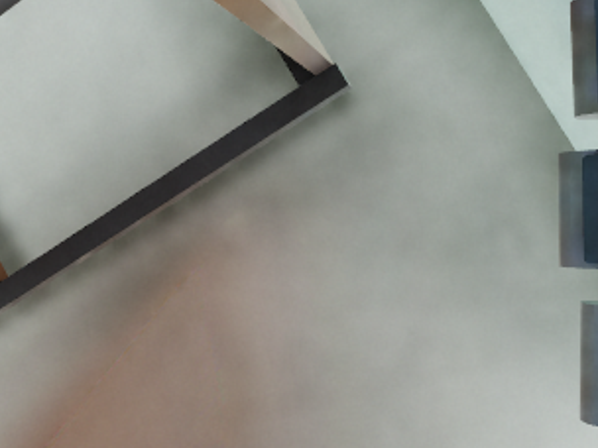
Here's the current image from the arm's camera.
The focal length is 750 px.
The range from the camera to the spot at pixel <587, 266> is 15.3cm.
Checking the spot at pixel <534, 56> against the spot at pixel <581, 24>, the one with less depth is the spot at pixel <581, 24>.
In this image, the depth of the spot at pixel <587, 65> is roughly 15.2cm.
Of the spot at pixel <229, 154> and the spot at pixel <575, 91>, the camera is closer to the spot at pixel <575, 91>.
